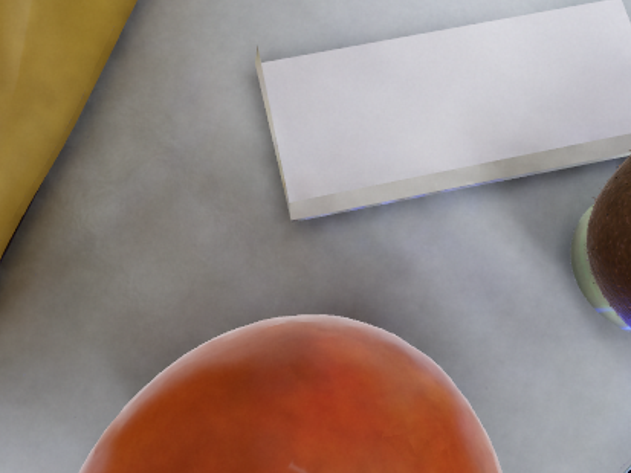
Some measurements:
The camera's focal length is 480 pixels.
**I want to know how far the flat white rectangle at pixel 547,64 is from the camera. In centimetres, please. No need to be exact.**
15

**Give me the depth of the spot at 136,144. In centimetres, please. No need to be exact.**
16

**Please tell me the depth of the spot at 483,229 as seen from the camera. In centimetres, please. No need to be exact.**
14

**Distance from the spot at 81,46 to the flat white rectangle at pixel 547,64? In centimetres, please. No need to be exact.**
14

